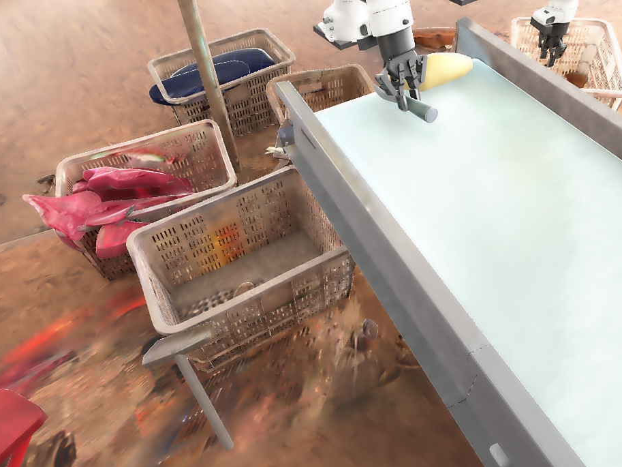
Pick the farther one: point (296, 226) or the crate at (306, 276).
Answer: point (296, 226)
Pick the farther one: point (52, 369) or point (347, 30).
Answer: point (347, 30)
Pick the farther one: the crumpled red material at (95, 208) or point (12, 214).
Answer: point (12, 214)
